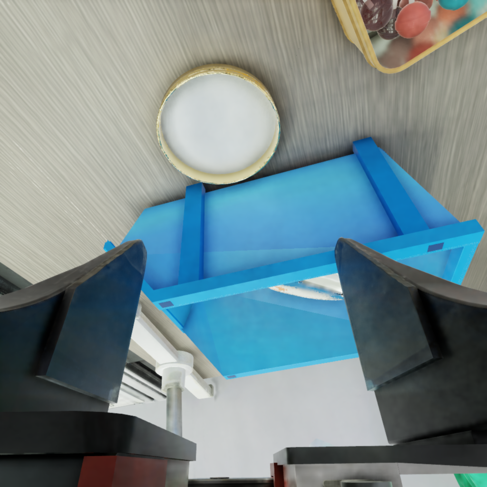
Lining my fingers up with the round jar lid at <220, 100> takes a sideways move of 1.2 cm to the left.
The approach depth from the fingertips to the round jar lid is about 12.1 cm.
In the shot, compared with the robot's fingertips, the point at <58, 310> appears lower.
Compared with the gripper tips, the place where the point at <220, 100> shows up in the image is higher.
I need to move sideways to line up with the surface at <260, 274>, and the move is 1.2 cm to the right.
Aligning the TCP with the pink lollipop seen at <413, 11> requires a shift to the right.
